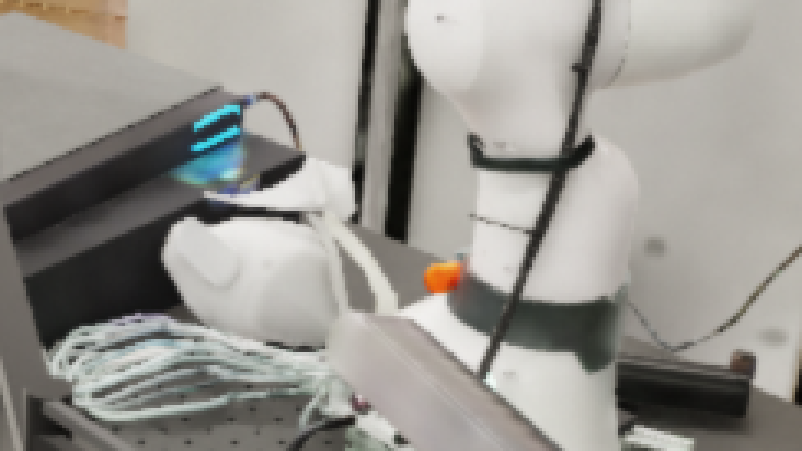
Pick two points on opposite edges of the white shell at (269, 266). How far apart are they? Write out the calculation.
Actual size ≈ 15.8 cm
Edge pixels: (184, 298), (354, 235)
Size in the image = √((354 - 184)² + (298 - 235)²) = 181 px
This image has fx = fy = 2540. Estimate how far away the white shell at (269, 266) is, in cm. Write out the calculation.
Distance = focal length × actual size / size in the image = 2540 × 15.8 / 181 = 221.7 cm
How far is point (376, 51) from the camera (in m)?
2.973
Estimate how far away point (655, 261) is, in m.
3.005
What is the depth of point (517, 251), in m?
1.768
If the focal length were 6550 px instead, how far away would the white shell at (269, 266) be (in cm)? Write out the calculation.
Distance = focal length × actual size / size in the image = 6550 × 15.8 / 181 = 571.8 cm
